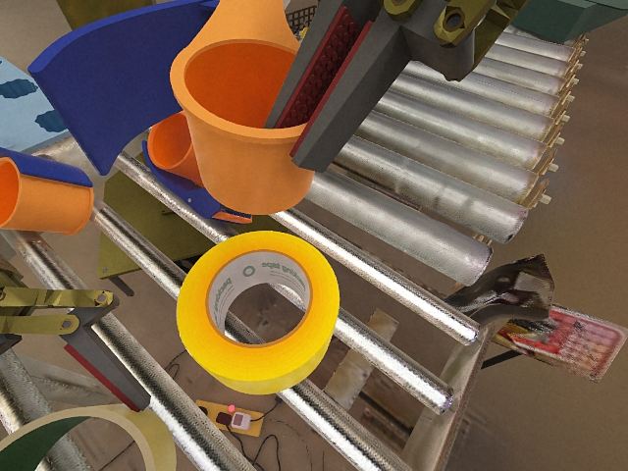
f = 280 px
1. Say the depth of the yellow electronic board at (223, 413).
Seen from the camera, the yellow electronic board at (223, 413) lies at a depth of 29.9 inches.
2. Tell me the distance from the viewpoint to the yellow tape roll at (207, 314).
Relative to the camera, the yellow tape roll at (207, 314) sits at a depth of 8.0 inches.
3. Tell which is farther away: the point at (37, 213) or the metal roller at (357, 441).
From the camera's viewpoint, the farther of the point at (37, 213) and the metal roller at (357, 441) is the point at (37, 213).
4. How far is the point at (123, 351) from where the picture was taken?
Seen from the camera, the point at (123, 351) lies at a depth of 9.4 inches.
